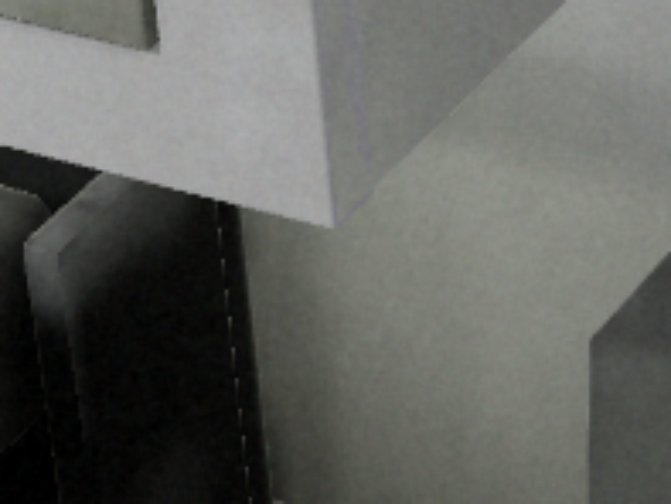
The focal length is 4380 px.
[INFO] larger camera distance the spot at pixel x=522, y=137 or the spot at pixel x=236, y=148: the spot at pixel x=522, y=137
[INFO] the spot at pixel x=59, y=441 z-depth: 4 feet
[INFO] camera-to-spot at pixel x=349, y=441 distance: 5 feet
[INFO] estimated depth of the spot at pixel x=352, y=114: 3 feet
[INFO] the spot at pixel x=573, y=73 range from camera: 4 feet
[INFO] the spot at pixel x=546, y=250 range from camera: 5 feet
